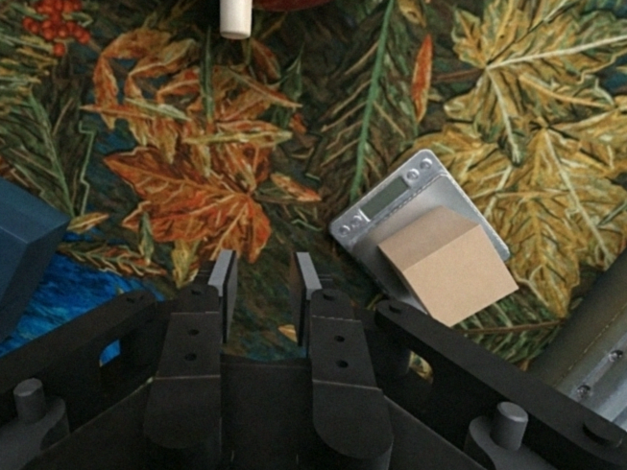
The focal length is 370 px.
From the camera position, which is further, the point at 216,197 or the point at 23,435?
the point at 216,197

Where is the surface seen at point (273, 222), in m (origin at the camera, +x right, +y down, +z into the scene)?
(-0.041, -0.012, 0.334)

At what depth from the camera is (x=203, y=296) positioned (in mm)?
108

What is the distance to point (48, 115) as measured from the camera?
27.7 cm

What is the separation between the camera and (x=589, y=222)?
374 mm

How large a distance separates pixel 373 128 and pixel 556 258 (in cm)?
20.9

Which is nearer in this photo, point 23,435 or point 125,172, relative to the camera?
point 23,435

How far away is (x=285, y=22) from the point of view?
0.939 ft

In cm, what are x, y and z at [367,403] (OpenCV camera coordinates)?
(0.8, 2.8, 6.5)

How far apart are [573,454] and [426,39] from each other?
304 mm

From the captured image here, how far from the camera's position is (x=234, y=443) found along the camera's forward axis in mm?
62

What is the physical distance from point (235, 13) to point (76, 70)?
7.48 inches

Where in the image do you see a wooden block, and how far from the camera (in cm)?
(464, 254), 28.2 cm

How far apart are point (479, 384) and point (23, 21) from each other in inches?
14.57

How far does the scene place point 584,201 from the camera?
1.211 ft

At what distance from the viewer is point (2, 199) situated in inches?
10.22

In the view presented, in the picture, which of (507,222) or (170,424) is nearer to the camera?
(170,424)

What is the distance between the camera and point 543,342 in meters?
0.408
